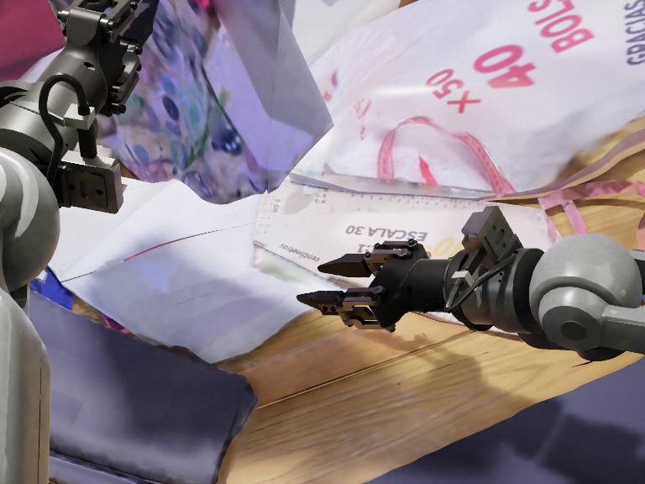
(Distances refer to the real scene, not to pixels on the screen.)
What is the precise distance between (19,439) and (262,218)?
2.673 feet

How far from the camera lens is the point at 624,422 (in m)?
1.59

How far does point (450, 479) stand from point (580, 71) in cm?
51.9

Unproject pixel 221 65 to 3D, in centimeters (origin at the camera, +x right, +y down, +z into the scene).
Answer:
(-8.6, -15.0, 138.4)

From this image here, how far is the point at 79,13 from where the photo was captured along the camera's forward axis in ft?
3.83

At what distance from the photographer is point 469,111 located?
1.77 metres

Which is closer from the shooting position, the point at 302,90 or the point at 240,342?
the point at 302,90

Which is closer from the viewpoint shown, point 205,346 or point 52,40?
point 205,346

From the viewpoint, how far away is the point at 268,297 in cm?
169.4

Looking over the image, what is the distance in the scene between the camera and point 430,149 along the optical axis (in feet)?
5.84

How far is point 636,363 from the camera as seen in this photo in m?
1.64

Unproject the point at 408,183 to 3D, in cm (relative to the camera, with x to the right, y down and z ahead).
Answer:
(9.4, -6.4, 178.0)

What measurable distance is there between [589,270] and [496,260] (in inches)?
3.61

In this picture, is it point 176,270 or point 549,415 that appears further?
point 176,270

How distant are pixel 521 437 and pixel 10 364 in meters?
0.72

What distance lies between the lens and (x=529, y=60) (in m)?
1.80

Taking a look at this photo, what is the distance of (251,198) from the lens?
178.7cm
